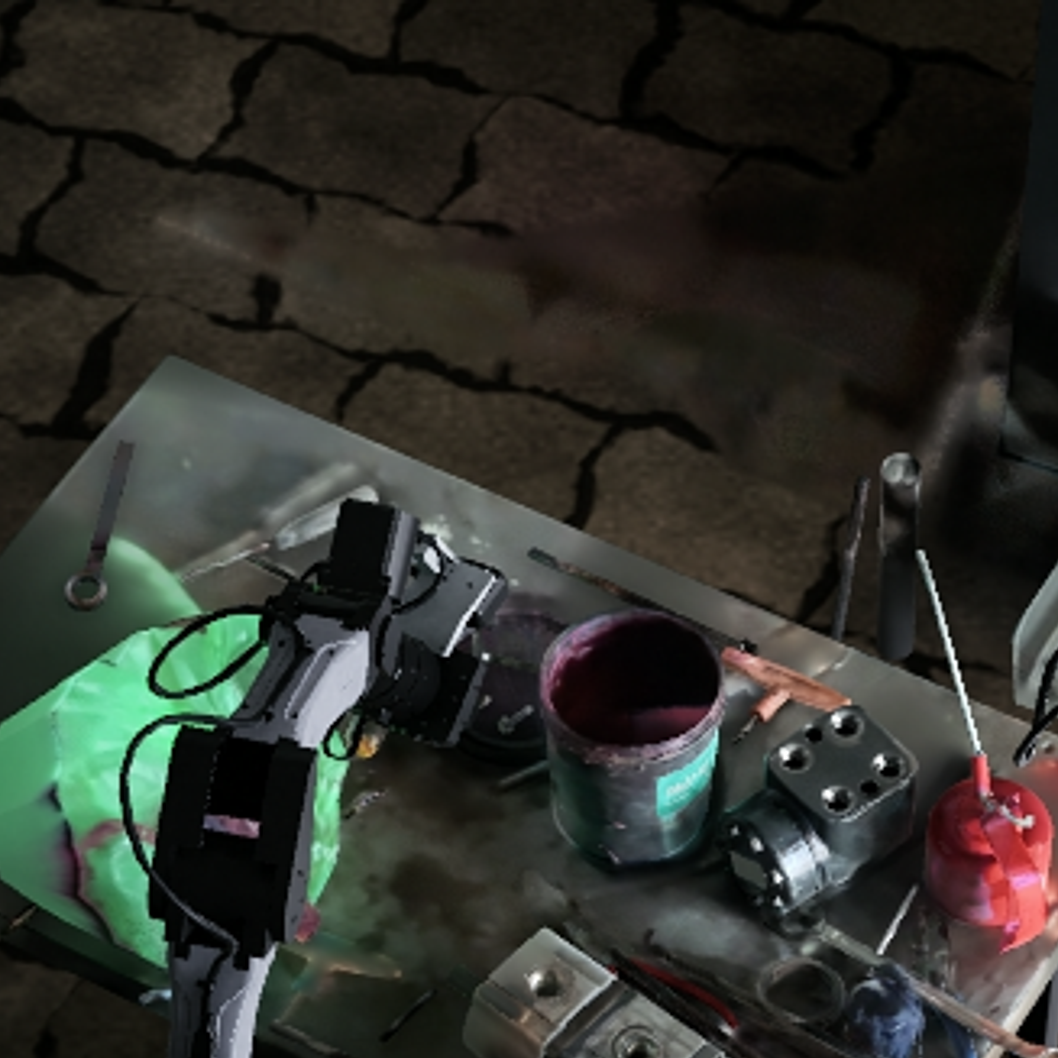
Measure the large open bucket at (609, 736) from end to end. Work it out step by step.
Actual size ~ 18.3 cm
Edges: (632, 608), (632, 863)
Apparent size = 863 - 608 = 255 px
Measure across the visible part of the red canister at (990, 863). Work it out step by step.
Actual size ~ 8.6 cm
Edges: (925, 863), (1047, 863)
Apparent size = 1047 - 925 = 122 px
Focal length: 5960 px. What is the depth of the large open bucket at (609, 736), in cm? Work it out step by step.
Depth = focal length * actual size / apparent size = 5960 * 18.3 / 255 = 427.7 cm
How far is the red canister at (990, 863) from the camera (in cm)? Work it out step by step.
Depth = focal length * actual size / apparent size = 5960 * 8.6 / 122 = 420.1 cm
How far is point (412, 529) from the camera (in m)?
4.050
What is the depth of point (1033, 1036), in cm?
452.2
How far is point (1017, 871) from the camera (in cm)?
413.3
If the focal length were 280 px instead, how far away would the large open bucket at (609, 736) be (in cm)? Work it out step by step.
Depth = focal length * actual size / apparent size = 280 * 18.3 / 255 = 20.1 cm
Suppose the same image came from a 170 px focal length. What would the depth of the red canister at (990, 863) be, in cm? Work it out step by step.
Depth = focal length * actual size / apparent size = 170 * 8.6 / 122 = 12.0 cm
